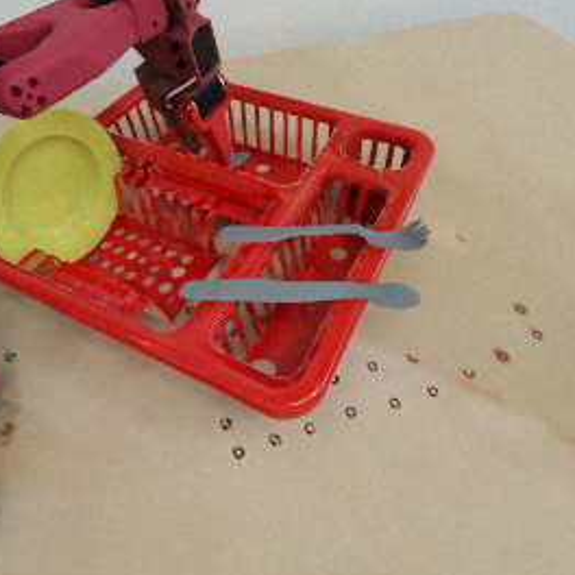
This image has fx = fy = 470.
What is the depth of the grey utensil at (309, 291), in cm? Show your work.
True size ≈ 14.7 cm
Opposite edges: (183, 286), (420, 297)
Size in pixels = √((420 - 183)² + (297 - 286)²) = 237 px
Distance = focal length × true size / size in pixels = 470 × 14.7 / 237 = 29.2 cm
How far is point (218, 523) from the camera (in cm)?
26.7
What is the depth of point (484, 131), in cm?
51.7
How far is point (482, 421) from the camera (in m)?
0.303
